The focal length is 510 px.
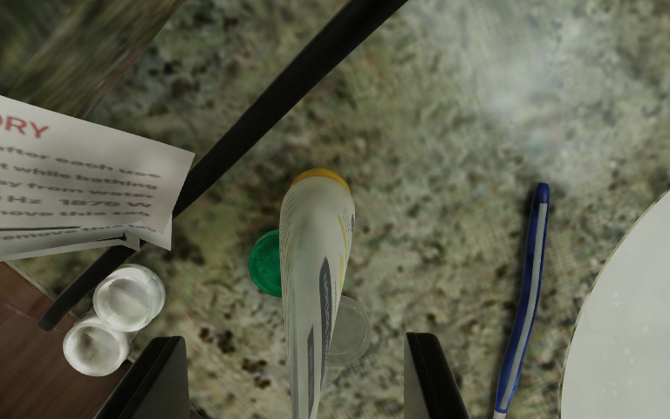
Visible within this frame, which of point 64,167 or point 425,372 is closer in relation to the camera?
point 425,372

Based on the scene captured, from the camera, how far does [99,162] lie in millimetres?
146

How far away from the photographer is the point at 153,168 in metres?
0.149

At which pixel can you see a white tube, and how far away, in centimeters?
[310,264], 10.5 centimeters

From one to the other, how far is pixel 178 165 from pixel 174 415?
7.5 centimetres

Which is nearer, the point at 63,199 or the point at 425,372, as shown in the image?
the point at 425,372

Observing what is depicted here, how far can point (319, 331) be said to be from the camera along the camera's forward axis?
0.375 ft

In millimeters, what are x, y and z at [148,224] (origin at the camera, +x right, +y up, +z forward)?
(-63, -5, 170)

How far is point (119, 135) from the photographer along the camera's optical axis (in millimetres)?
141

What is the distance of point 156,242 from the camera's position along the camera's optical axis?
177 mm

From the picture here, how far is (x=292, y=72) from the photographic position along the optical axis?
0.118 meters

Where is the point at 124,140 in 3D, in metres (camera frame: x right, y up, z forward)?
(-0.059, 0.019, 0.142)

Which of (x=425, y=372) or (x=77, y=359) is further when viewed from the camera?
(x=77, y=359)

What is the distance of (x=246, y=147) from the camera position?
13.9cm

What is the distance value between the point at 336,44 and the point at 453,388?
0.236ft

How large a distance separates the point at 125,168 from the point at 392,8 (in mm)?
92

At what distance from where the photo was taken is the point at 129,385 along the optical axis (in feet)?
0.270
